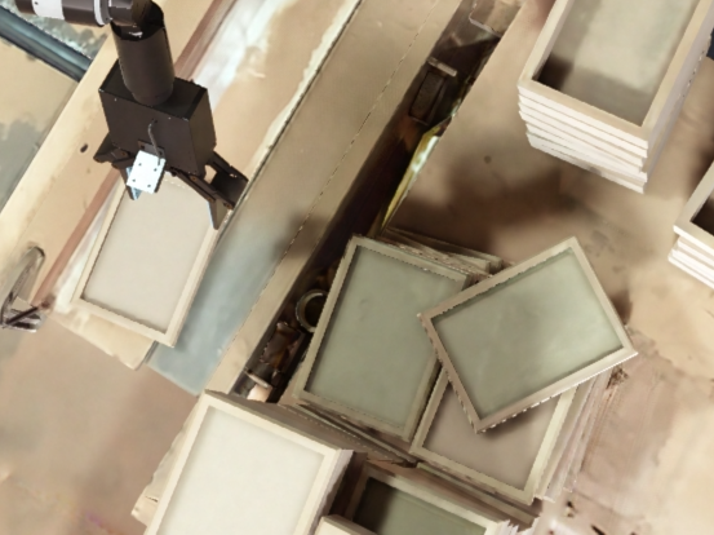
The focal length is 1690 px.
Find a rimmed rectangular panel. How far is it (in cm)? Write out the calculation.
Pixel: (355, 370)
Endpoints: (351, 419), (411, 254)
Span in the image = sqrt((411 - 351)^2 + (419 - 254)^2) = 176 px
Actual span ≈ 17.7 cm
Depth = focal length * actual span / span in the image = 1690 * 17.7 / 176 = 170.0 cm
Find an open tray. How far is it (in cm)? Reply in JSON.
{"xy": [651, 7], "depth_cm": 157.3}
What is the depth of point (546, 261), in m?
1.68
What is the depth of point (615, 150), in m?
1.62
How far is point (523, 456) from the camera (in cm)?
165.9
